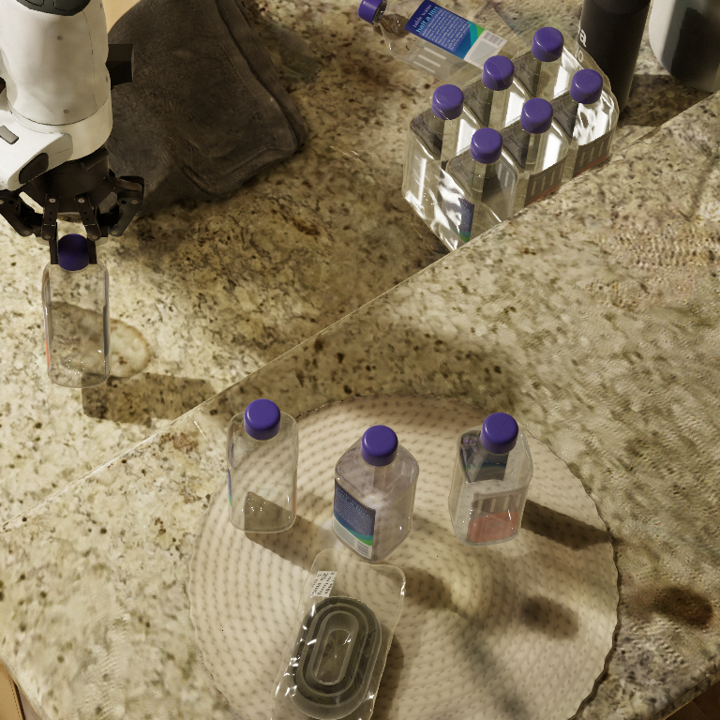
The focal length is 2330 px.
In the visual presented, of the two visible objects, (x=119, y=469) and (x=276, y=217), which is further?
(x=276, y=217)

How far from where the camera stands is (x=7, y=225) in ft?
7.825

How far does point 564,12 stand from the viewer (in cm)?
254.5

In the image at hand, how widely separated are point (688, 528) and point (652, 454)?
0.080 meters

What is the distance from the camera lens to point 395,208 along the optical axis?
2412 mm

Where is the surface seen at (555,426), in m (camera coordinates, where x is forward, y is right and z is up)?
(2.163, 0.181, -0.061)

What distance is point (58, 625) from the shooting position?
204.8cm

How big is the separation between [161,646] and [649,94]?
0.851m

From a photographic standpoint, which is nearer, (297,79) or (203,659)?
(203,659)

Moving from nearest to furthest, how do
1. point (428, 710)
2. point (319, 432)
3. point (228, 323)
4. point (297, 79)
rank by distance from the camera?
point (428, 710) < point (319, 432) < point (228, 323) < point (297, 79)

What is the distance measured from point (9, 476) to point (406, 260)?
461 mm

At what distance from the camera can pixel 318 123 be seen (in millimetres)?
2461

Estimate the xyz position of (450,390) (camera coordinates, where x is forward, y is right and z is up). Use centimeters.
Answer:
(217.7, 8.4, -2.8)

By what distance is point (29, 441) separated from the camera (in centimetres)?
226.6

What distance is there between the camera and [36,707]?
2021 millimetres

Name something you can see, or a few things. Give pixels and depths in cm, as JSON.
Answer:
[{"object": "clear container", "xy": [354, 609], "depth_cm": 202.0}, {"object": "water bottle", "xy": [252, 487], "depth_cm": 200.6}]

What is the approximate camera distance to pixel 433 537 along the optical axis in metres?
2.098

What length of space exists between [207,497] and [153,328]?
277 millimetres
